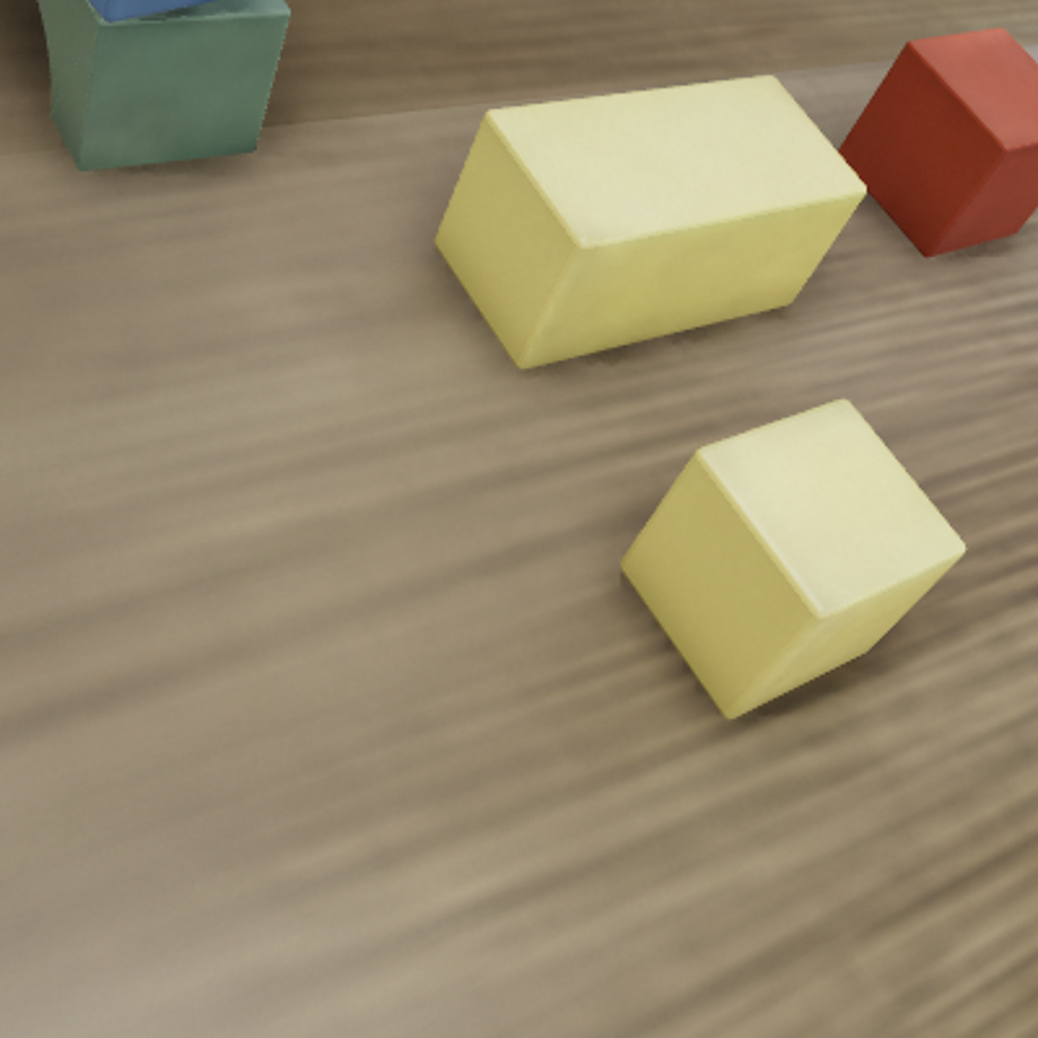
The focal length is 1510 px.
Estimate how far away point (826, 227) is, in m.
0.246
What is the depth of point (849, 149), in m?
0.294
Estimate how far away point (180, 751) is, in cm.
17.7
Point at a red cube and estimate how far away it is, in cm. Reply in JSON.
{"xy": [945, 169], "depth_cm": 27.8}
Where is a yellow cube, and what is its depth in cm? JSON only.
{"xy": [818, 574], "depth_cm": 18.9}
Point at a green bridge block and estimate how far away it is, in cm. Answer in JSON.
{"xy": [224, 63], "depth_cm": 22.2}
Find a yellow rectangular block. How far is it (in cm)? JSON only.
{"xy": [572, 253], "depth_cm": 21.3}
